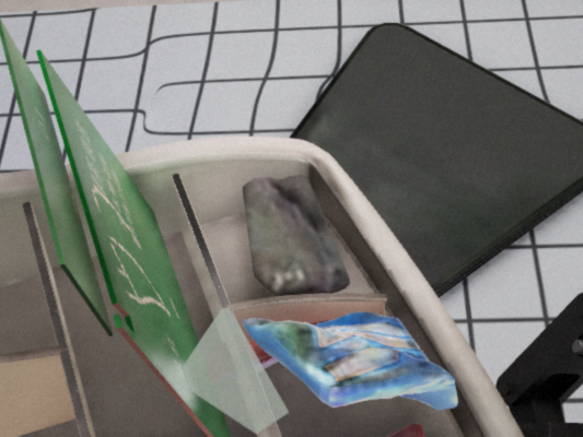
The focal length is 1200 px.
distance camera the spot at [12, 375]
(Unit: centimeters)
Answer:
30.6 cm
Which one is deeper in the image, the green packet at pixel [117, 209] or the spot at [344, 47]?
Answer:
the spot at [344, 47]
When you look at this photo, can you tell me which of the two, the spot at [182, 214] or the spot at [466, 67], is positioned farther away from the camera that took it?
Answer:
the spot at [466, 67]
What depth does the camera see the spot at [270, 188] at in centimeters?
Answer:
36.5 cm
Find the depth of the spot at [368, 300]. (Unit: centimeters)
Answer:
33.6 cm
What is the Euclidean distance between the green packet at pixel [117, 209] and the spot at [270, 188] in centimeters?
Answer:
6.9 cm
